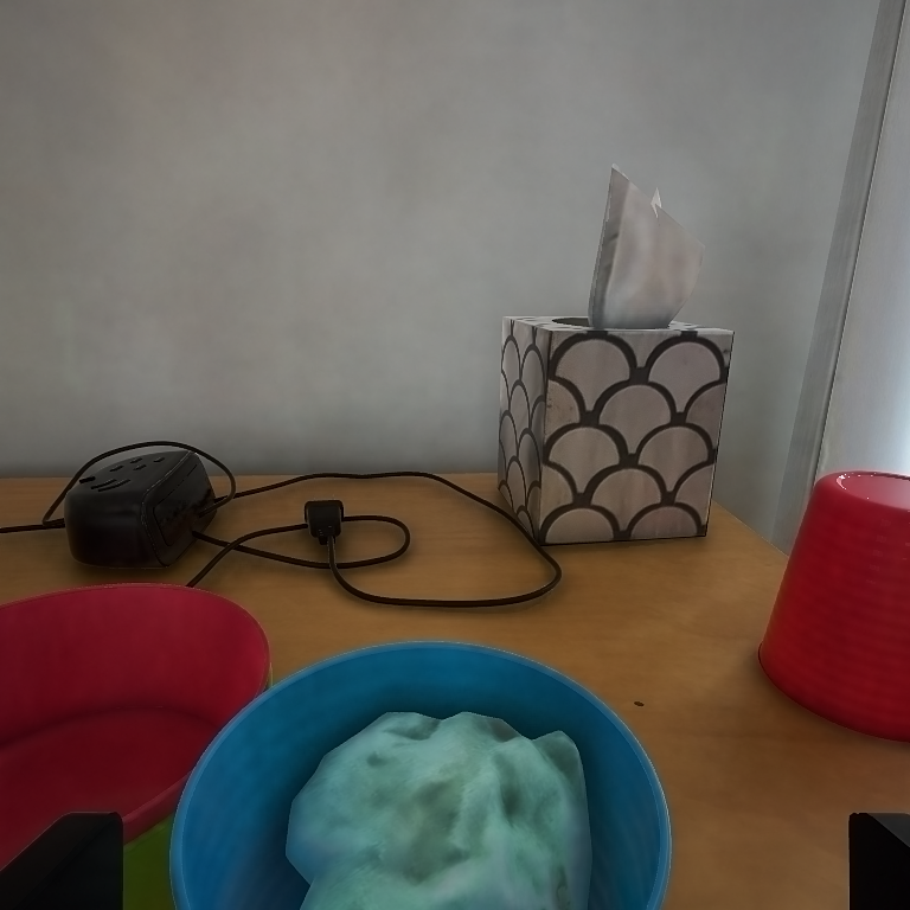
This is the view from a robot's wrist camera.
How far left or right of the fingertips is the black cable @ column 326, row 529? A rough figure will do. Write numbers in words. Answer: Left eight centimetres.
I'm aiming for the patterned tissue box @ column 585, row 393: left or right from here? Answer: Right.
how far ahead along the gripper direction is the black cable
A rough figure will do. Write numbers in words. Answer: Twenty-eight centimetres.
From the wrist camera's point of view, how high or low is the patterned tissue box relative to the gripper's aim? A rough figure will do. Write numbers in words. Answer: Up nine centimetres.
